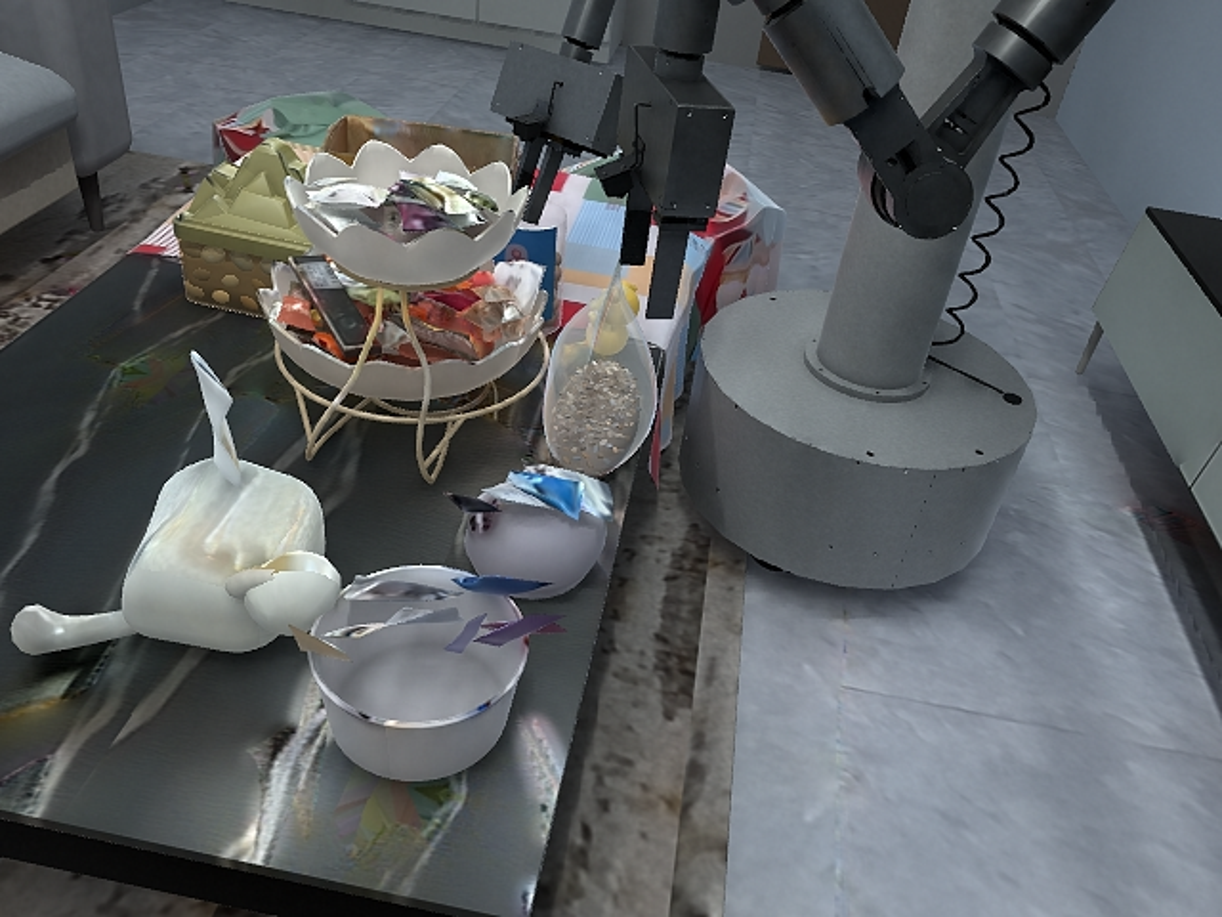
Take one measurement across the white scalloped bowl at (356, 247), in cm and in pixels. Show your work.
Real span ~ 18.8 cm
Edge pixels: (290, 204), (518, 222)
Span in the image = sqrt((518 - 290)**2 + (222 - 204)**2) = 229 px
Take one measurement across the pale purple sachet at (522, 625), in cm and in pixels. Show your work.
Real span ~ 7.0 cm
Edge pixels: (458, 635), (559, 620)
Span in the image = sqrt((559 - 458)**2 + (635 - 620)**2) = 102 px
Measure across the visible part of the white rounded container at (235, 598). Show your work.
Real span ~ 13.8 cm
Edge pixels: (174, 473), (177, 641)
Span in the image = sqrt((177 - 174)**2 + (641 - 473)**2) = 168 px
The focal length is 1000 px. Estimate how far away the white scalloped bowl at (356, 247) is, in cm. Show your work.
Distance from the camera = focal length * real span / span in the image = 1000 * 18.8 / 229 = 82.1 cm
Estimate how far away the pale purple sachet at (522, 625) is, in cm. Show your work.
Distance from the camera = focal length * real span / span in the image = 1000 * 7.0 / 102 = 68.6 cm
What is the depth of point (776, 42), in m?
0.770
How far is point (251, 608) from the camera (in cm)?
71.1
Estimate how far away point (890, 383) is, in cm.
144.7
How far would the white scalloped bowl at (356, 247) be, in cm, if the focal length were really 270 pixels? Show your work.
Distance from the camera = focal length * real span / span in the image = 270 * 18.8 / 229 = 22.2 cm
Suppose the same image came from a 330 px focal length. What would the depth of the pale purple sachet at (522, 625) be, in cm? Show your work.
Distance from the camera = focal length * real span / span in the image = 330 * 7.0 / 102 = 22.6 cm
